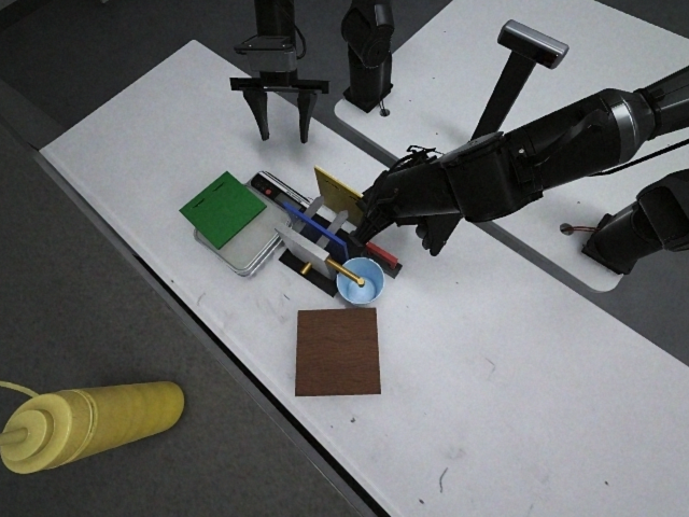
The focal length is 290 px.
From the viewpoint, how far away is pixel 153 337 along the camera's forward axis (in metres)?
0.436

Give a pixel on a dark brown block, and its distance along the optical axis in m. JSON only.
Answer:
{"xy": [333, 341], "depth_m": 0.462}

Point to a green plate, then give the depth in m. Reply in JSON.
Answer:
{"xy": [220, 219], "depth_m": 0.553}

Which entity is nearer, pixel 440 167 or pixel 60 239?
pixel 440 167

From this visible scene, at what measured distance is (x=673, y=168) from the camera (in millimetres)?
570

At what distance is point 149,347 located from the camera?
43.2cm

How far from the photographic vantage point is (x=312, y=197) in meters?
0.604

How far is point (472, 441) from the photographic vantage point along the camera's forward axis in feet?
1.443

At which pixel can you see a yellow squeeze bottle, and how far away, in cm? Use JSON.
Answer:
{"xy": [111, 408], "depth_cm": 29.0}

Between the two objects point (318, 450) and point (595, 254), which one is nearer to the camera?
point (318, 450)

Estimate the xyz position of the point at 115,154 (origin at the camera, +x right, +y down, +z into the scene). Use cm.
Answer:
(-52.0, -23.8, 68.1)

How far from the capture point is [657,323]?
3.761 ft

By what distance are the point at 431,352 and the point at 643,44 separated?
0.918 m

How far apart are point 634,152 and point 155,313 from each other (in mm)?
571

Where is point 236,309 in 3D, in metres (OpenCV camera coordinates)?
(-0.196, 0.094, 0.538)

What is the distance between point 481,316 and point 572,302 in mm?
160

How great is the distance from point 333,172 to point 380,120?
0.589ft

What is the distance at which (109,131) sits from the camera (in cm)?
70.6

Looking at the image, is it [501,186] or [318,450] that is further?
[318,450]

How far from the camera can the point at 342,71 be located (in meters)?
1.739
